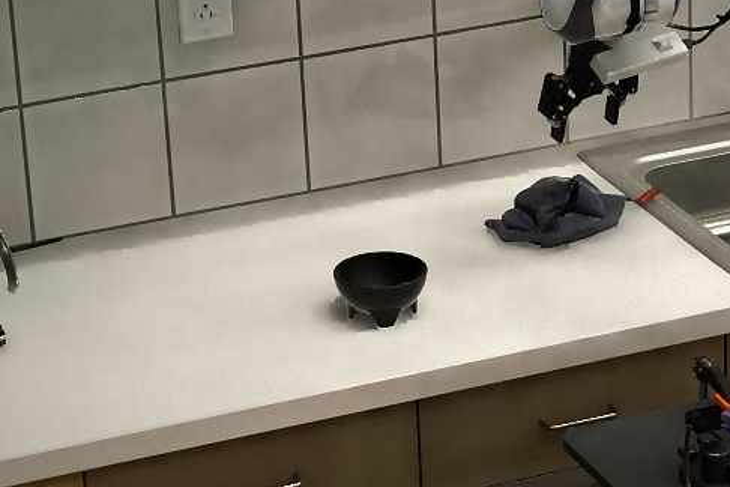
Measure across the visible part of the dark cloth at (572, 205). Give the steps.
Real size ≈ 9.3 cm
Edge pixels: (565, 177), (581, 240)
Size in pixels = √((581 - 565)² + (240 - 177)²) = 65 px
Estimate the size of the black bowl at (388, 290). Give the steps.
Real size ≈ 10.7 cm
Edge pixels: (338, 289), (422, 289)
Size in pixels = 422 - 338 = 84 px
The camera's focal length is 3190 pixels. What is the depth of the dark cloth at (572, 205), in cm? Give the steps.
Distance = focal length · real size / size in pixels = 3190 · 9.3 / 65 = 456.4 cm
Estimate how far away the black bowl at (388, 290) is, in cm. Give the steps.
Distance = focal length · real size / size in pixels = 3190 · 10.7 / 84 = 406.3 cm
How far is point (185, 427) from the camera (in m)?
3.868
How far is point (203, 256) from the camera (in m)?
4.333
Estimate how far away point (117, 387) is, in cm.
396.1
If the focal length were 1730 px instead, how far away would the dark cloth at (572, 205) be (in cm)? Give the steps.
Distance = focal length · real size / size in pixels = 1730 · 9.3 / 65 = 247.5 cm
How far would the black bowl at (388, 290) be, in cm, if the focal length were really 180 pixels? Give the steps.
Distance = focal length · real size / size in pixels = 180 · 10.7 / 84 = 22.9 cm
